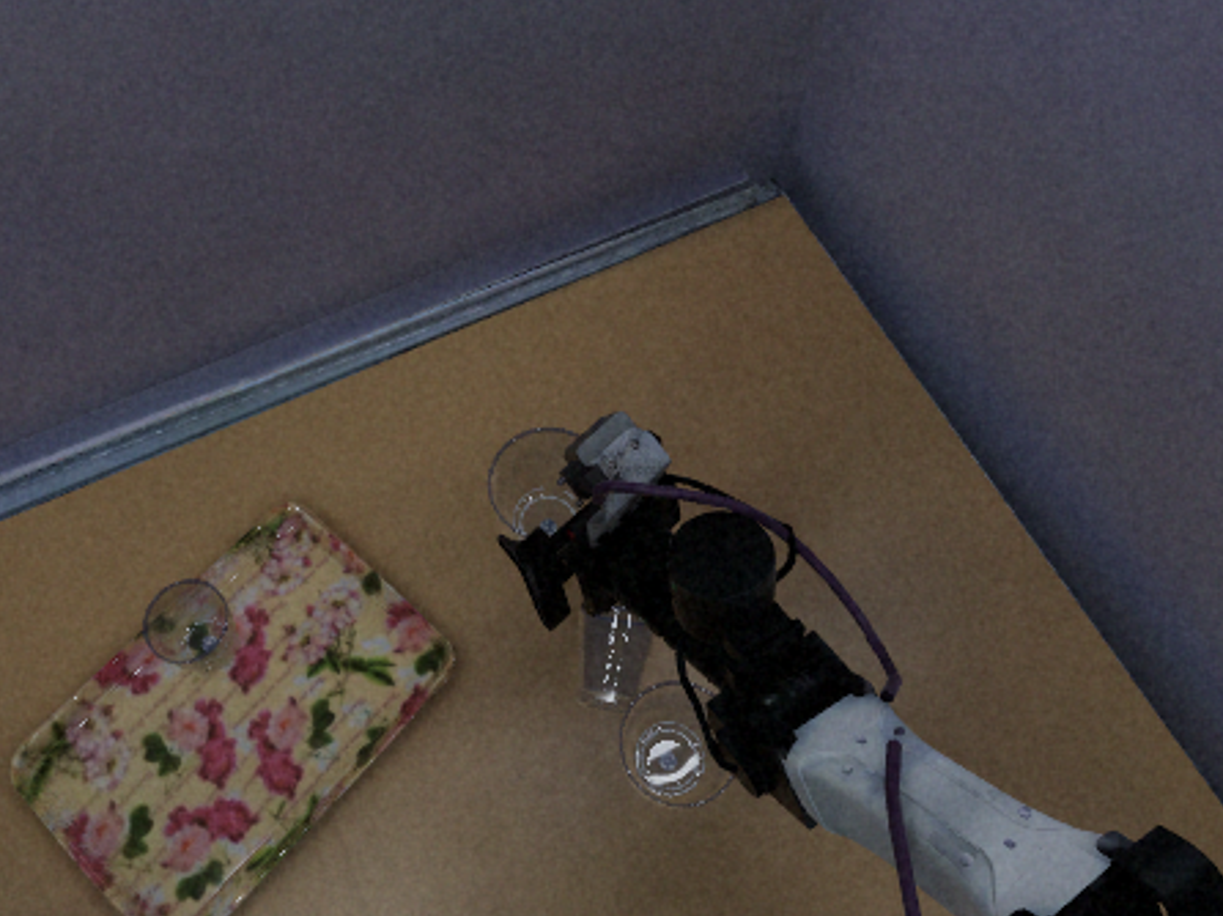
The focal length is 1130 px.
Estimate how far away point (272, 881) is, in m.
0.83
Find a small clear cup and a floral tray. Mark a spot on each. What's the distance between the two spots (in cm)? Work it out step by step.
Small clear cup: pixel (190, 629), depth ≈ 90.5 cm
Floral tray: pixel (196, 758), depth ≈ 86.8 cm
Gap in the image plane ≈ 9.1 cm
Depth gap = 90.5 - 86.8 = 3.7 cm
Straight-line distance = √(gap in the image plane² + depth gap²) = √(9.1² + 3.7²) = 9.8 cm
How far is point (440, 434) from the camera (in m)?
0.99
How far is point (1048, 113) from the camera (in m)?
0.80
